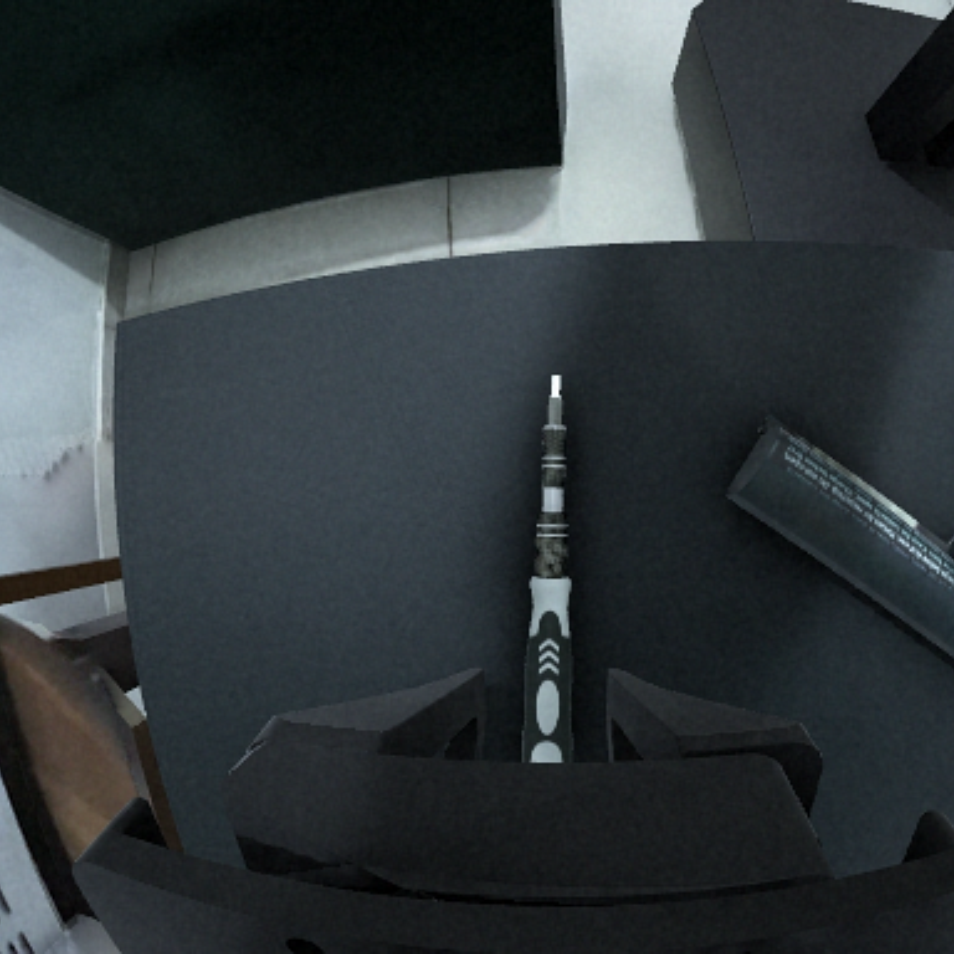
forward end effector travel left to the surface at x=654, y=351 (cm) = 6
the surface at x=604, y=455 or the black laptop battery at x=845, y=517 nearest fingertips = surface at x=604, y=455
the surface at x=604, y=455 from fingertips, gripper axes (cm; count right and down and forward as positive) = (2, -5, 5)
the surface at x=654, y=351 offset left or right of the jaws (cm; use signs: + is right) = 3
